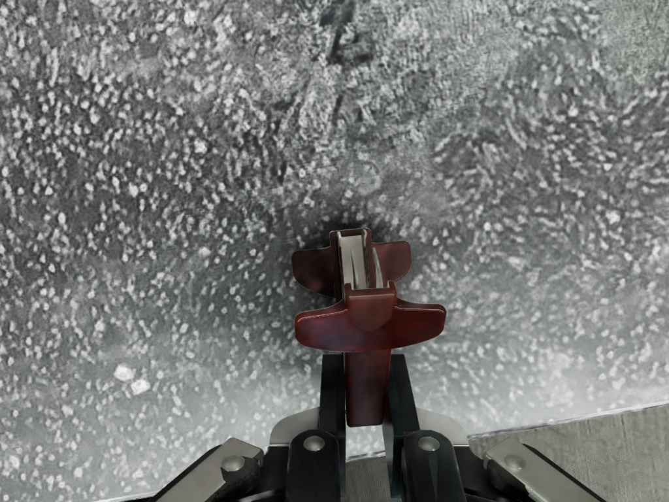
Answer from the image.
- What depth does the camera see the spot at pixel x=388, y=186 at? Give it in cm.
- 19.5 cm
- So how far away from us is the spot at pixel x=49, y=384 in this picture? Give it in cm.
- 19.9 cm
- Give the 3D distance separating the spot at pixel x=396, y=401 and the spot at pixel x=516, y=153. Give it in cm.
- 9.3 cm
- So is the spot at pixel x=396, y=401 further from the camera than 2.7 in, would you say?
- yes
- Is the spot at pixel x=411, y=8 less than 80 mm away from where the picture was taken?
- no
